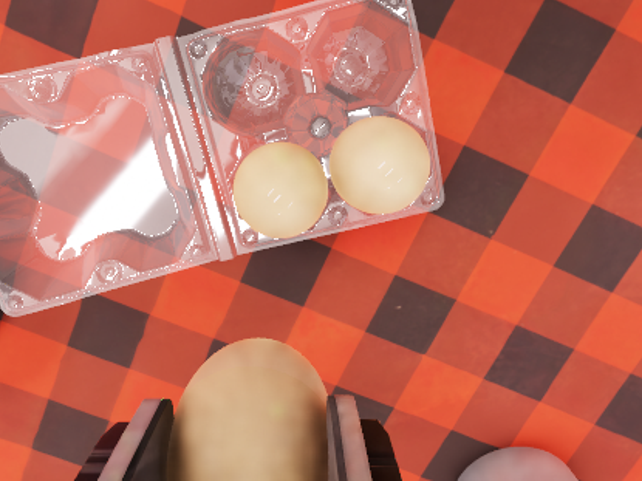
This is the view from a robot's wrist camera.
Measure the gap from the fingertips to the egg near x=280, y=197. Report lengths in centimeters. 9.0 cm
